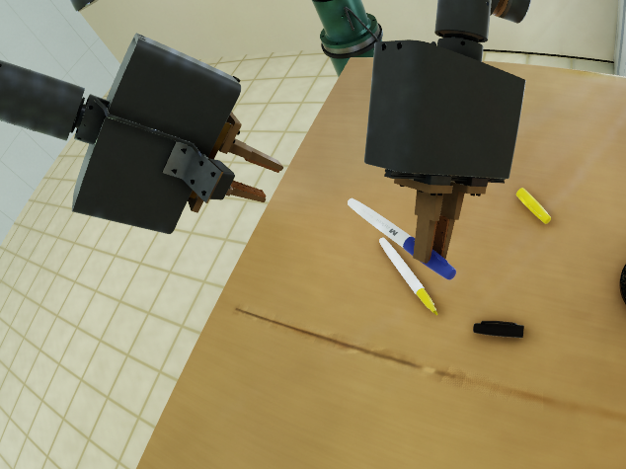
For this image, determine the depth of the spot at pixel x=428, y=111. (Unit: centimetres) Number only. 28.1
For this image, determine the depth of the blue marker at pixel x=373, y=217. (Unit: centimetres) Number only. 40.6
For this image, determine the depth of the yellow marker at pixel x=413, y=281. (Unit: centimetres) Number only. 49.0
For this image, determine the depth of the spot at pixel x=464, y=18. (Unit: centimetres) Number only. 29.0
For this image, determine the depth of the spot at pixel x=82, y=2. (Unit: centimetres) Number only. 65.7
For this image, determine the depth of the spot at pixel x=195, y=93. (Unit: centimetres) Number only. 30.7
